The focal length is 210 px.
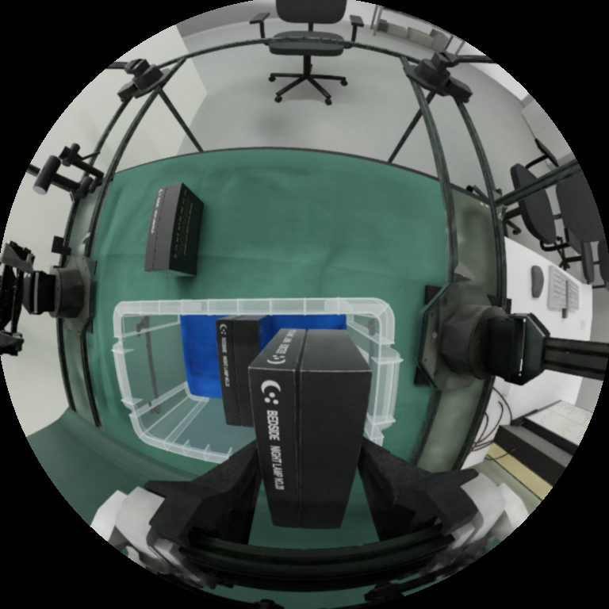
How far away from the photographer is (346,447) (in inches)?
3.38

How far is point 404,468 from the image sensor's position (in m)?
0.069

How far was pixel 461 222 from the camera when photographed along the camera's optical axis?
1.138ft

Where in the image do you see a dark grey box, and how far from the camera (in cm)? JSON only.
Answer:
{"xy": [337, 396], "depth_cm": 8.4}

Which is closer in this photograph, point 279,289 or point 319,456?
point 319,456

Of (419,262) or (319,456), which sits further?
(419,262)

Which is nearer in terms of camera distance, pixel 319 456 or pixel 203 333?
pixel 319 456

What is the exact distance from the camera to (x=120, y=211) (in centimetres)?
34.1

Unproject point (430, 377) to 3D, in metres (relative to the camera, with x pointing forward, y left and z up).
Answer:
(0.321, -0.228, -0.132)

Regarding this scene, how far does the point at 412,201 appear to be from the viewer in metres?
0.344

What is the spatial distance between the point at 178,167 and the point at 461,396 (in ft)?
2.651

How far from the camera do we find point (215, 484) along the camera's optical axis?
0.198 ft

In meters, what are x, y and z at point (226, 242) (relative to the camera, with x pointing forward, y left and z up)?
(0.344, 0.137, 0.109)

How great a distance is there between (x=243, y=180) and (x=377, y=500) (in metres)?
0.456

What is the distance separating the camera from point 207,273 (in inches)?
13.58

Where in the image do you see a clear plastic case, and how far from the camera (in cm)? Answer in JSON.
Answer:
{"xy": [148, 359], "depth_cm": 23.1}

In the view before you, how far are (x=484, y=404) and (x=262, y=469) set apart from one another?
20.88 inches

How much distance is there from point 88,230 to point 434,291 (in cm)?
82.4

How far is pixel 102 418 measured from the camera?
0.349 metres
